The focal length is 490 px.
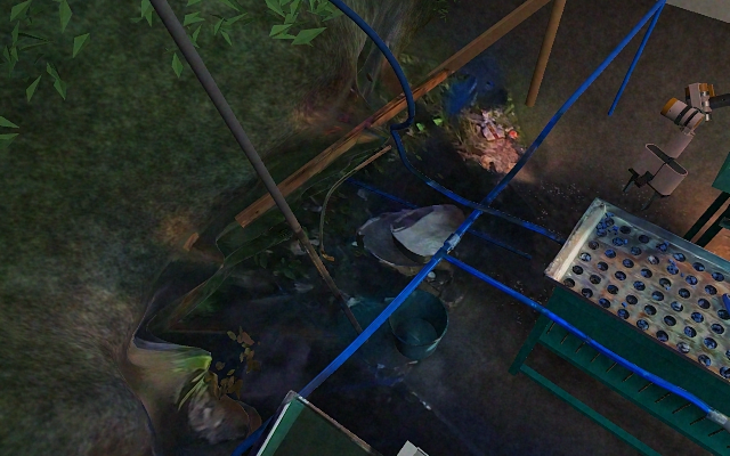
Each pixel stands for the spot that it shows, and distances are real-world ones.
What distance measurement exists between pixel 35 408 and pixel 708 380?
1723 millimetres

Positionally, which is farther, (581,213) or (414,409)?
(581,213)

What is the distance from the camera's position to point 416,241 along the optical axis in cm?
235.3

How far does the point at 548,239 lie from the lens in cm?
259.6

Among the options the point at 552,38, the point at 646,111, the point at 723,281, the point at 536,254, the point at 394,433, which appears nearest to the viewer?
the point at 723,281

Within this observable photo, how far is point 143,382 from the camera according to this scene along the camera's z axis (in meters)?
1.468

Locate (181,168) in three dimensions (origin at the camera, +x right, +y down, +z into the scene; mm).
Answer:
(-577, -189, 1557)

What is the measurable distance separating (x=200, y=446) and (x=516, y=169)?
1458 millimetres

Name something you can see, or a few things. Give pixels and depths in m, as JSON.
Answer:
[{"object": "dark teal bucket", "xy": [427, 316], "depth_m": 2.327}, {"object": "blue pipe", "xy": [347, 353], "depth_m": 1.596}, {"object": "green table", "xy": [724, 174], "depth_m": 1.758}]

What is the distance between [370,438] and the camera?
2.076 m

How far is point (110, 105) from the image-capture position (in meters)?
1.364

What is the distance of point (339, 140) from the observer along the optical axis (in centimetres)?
167.5

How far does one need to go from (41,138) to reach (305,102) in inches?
30.68

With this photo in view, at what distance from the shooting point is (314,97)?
171.3cm

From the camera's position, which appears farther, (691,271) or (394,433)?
(394,433)

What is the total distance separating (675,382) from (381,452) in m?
1.128

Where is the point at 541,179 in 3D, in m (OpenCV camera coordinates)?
(1.009, -0.277, 2.830)

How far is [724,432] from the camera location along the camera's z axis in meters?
1.635
